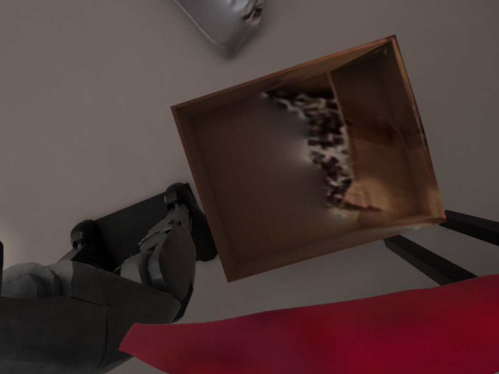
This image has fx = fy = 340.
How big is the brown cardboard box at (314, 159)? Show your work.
Real span ~ 38.6 cm
Opposite edges: (199, 195), (423, 127)
Span in the image = sqrt((423 - 199)**2 + (195 - 127)**2) = 234 px
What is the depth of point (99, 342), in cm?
27.4
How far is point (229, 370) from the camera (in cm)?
9.3
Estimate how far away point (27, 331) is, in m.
0.212
